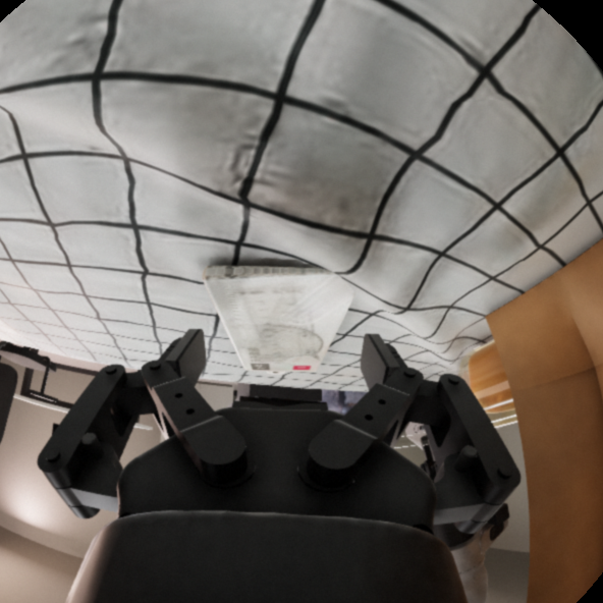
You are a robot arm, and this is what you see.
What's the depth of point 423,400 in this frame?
3.9 in.
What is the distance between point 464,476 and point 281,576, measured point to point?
2.8 in.
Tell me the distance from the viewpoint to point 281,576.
0.7 in.
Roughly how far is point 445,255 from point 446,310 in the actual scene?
2.4 in.
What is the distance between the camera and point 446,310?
6.9 in.
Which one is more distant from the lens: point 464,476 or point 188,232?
Point 188,232.
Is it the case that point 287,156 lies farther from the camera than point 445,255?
No.
